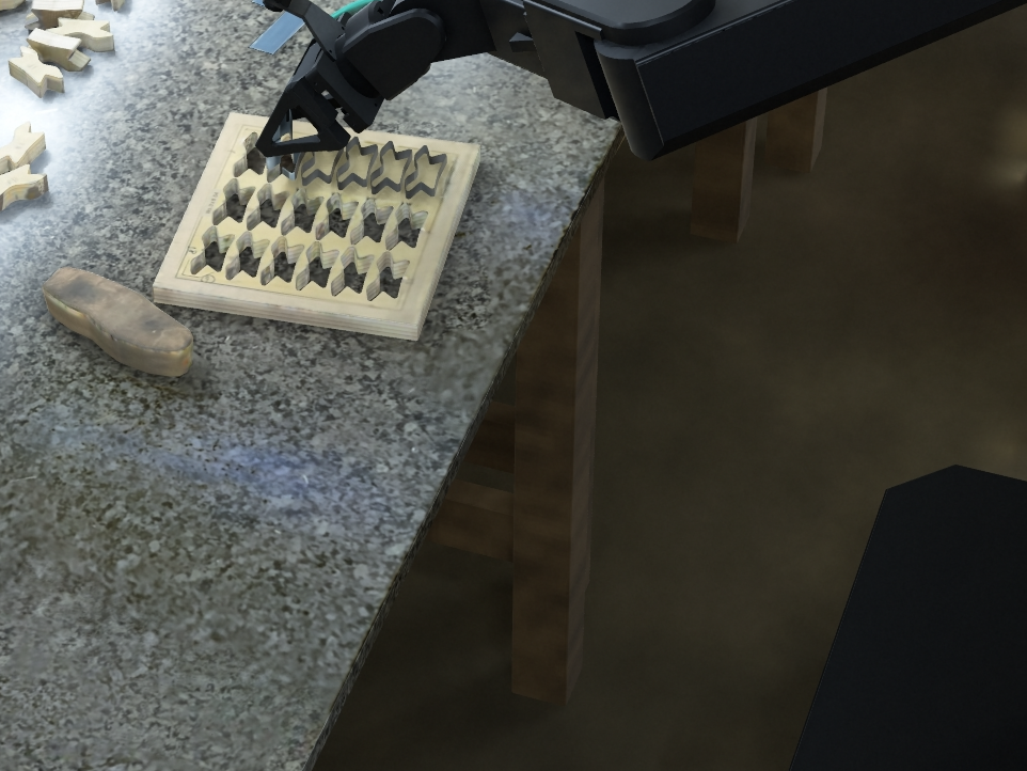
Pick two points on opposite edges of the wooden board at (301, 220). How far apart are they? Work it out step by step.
Real size ~ 21.7 cm
Endpoints: (189, 204), (451, 243)
Size in the image = sqrt((451 - 189)**2 + (243 - 204)**2) = 265 px
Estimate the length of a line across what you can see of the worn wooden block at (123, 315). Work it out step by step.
Real size ~ 5.2 cm
Endpoints: (101, 348), (138, 293)
Size in the image = sqrt((138 - 101)**2 + (348 - 293)**2) = 66 px
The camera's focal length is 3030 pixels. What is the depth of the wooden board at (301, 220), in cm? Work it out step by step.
Distance = focal length * real size / size in the image = 3030 * 21.7 / 265 = 248.1 cm
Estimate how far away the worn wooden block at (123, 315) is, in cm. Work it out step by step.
Distance = focal length * real size / size in the image = 3030 * 5.2 / 66 = 238.7 cm
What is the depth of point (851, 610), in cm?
311.1
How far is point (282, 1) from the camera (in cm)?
238.8
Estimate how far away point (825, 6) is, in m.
2.090
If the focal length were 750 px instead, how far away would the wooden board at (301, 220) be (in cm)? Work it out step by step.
Distance = focal length * real size / size in the image = 750 * 21.7 / 265 = 61.4 cm
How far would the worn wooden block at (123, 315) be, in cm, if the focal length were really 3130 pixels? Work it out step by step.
Distance = focal length * real size / size in the image = 3130 * 5.2 / 66 = 246.6 cm
